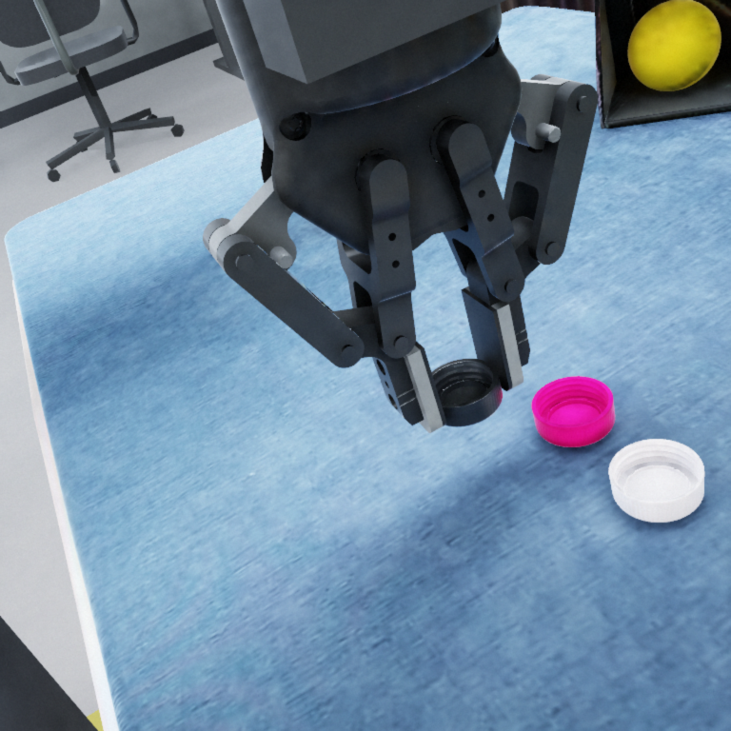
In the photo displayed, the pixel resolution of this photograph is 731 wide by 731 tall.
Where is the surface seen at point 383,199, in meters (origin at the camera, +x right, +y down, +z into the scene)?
(0.005, -0.048, 0.229)

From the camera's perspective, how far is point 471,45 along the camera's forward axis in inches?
7.99

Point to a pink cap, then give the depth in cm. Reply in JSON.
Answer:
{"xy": [575, 419], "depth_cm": 33.5}

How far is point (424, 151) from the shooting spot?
0.780ft

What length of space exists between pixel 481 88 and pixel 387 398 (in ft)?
0.371

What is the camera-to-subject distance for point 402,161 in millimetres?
236

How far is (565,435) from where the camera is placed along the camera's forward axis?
12.59 inches

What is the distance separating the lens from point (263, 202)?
23.1 cm

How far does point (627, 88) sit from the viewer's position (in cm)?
60.6

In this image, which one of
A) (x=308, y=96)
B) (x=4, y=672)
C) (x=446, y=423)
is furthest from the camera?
(x=4, y=672)

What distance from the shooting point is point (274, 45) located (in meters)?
0.155

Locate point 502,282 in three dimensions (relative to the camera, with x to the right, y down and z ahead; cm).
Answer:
(4.6, -2.8, 27.0)

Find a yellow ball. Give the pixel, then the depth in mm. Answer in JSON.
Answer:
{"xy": [694, 31], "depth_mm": 541}

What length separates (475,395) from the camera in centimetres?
30.4

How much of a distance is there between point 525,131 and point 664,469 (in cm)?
13.7

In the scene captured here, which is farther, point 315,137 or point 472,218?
point 472,218

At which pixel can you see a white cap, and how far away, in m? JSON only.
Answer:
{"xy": [650, 475], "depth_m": 0.299}

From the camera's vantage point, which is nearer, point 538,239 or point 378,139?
point 378,139

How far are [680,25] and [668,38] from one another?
0.011 meters

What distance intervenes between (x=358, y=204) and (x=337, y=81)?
44 millimetres
